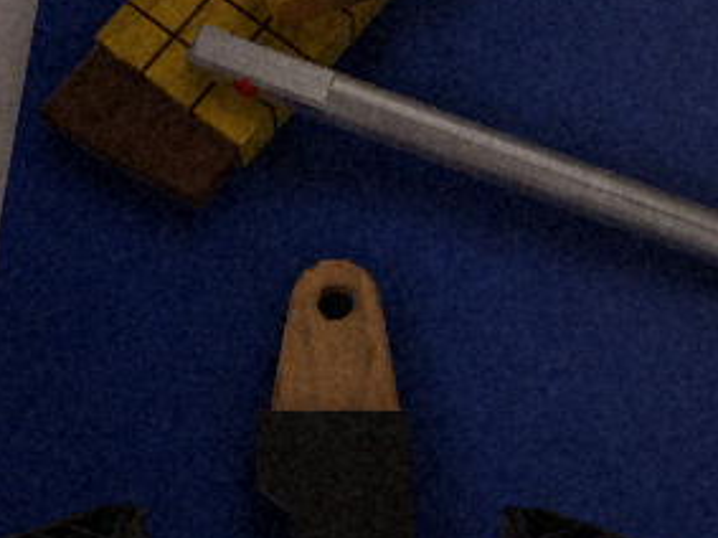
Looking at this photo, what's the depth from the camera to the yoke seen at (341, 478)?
Roughly 22.4 centimetres
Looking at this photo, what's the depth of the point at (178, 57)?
Roughly 24.2 centimetres
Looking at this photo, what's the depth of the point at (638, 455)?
Roughly 23.5 centimetres
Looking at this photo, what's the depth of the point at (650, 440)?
Roughly 23.5 centimetres
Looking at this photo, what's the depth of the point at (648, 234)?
Roughly 23.6 centimetres
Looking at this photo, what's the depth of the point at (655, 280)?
Roughly 24.3 centimetres
